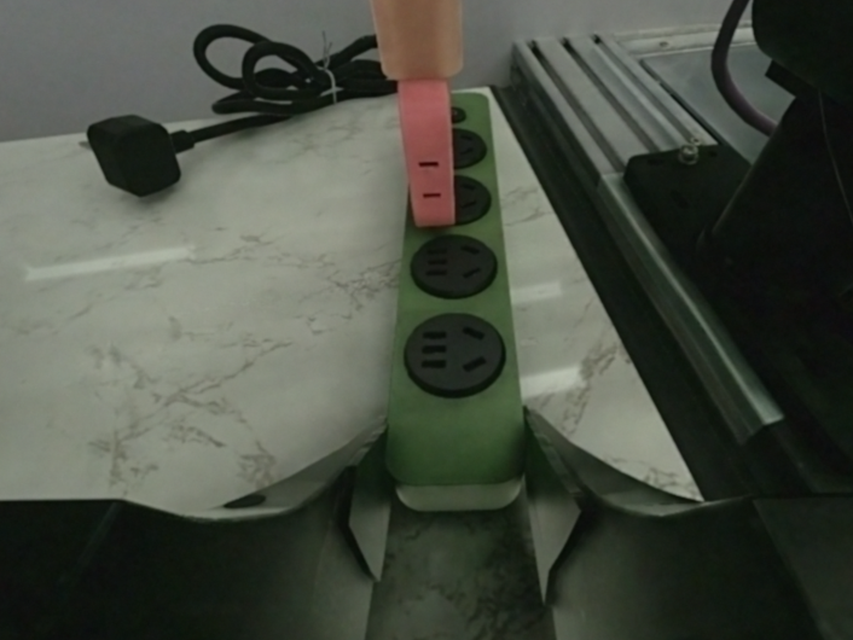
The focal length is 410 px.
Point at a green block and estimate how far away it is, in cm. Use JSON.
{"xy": [465, 453], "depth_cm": 12.7}
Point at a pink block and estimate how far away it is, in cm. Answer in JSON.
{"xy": [421, 121], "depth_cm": 13.6}
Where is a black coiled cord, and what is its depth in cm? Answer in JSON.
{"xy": [149, 164], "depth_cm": 23.0}
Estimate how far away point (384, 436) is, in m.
0.126
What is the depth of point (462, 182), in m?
0.199
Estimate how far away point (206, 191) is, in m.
0.252
